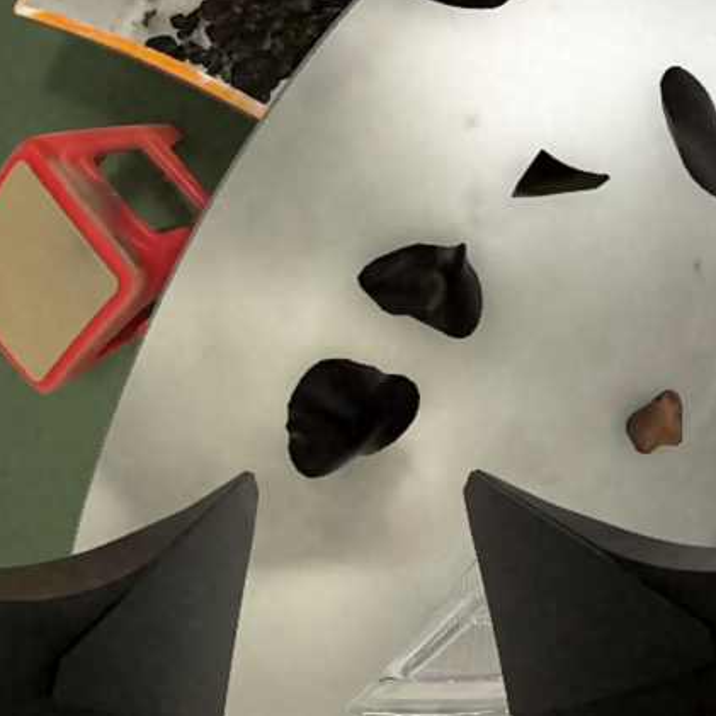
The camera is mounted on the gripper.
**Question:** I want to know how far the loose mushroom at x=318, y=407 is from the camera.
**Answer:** 13.1 centimeters.

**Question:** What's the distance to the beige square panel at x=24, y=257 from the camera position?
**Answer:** 40.4 centimeters.

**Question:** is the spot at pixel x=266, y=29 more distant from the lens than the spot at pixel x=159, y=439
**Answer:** Yep.

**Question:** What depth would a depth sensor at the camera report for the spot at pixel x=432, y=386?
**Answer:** 14.5 centimeters.

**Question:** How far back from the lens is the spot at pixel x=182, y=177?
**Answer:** 65.6 centimeters.

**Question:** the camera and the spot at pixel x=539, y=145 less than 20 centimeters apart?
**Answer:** Yep.

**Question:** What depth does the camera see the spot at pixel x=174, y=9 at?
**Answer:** 61.8 centimeters.

